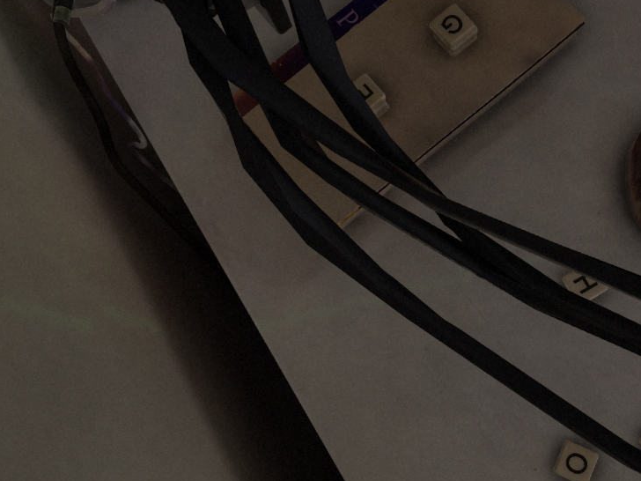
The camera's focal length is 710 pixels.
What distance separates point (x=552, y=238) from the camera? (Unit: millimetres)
410
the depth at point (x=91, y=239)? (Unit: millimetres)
434
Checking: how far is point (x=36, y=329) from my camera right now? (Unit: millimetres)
316
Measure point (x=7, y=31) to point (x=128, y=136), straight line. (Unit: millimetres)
164
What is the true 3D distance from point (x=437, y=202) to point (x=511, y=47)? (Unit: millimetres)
310
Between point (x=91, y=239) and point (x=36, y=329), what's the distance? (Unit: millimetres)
125
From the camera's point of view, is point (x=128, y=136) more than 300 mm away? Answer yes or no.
yes
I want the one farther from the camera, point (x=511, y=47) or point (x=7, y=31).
point (x=7, y=31)
